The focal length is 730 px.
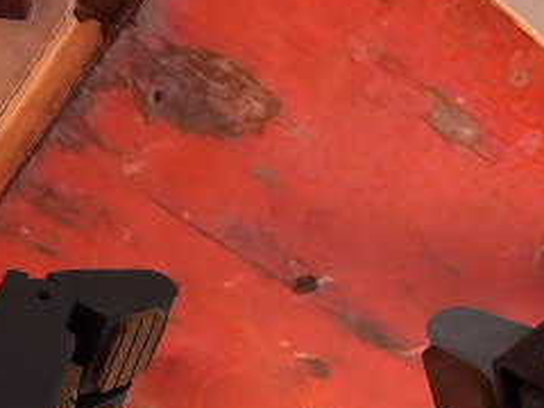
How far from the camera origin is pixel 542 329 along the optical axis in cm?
13.5

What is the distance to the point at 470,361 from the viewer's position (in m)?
0.143

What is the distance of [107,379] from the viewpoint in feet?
0.481

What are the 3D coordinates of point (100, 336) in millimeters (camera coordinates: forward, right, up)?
(141, -32, -25)

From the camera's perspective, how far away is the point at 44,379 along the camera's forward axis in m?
0.117

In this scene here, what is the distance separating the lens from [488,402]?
13.9 centimetres

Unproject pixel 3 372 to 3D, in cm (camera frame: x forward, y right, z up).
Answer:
(11.5, -4.1, -2.6)

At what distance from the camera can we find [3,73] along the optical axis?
40.4 cm

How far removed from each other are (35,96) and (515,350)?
337 mm

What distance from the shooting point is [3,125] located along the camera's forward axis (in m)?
0.417

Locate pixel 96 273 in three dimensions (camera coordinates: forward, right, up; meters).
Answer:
(0.151, -0.035, -0.014)

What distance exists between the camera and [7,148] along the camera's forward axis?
0.424 meters

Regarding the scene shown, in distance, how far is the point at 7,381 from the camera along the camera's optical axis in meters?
0.113
